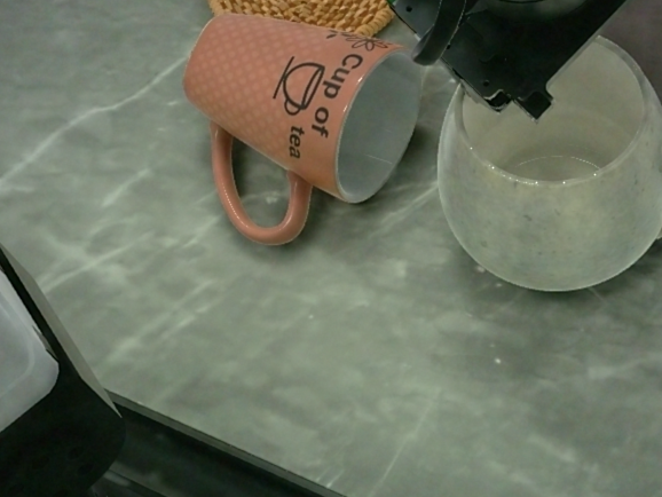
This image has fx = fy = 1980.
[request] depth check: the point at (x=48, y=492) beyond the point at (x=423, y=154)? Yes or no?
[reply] No.
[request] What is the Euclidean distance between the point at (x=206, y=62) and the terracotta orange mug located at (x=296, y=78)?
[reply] 1.9 inches.
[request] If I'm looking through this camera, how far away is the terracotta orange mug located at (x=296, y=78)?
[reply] 32.5 inches.
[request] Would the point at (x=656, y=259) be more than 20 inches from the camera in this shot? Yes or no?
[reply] Yes.
